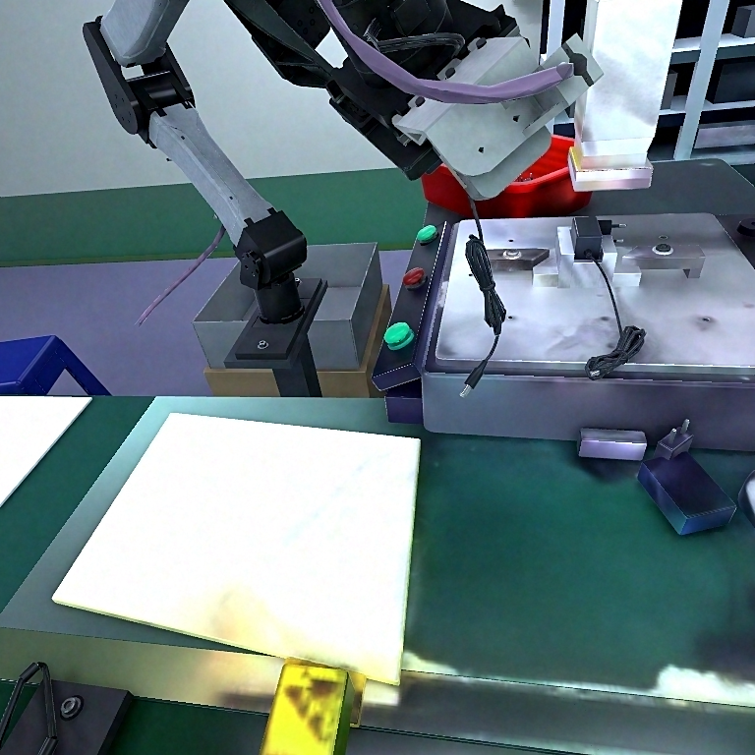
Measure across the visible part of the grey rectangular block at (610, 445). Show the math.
Physical size ~ 2.9 cm
Endpoints: (610, 458), (612, 429)
Size in the image = sqrt((612 - 610)**2 + (458 - 429)**2) = 29 px
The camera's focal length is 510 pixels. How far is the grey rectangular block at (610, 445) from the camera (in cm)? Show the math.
Depth = focal length * physical size / size in the image = 510 * 2.9 / 29 = 51.0 cm
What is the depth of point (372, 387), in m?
1.22
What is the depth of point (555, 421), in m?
0.52
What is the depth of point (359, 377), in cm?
116.4
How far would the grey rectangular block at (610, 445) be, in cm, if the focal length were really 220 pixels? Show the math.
Depth = focal length * physical size / size in the image = 220 * 2.9 / 29 = 22.0 cm
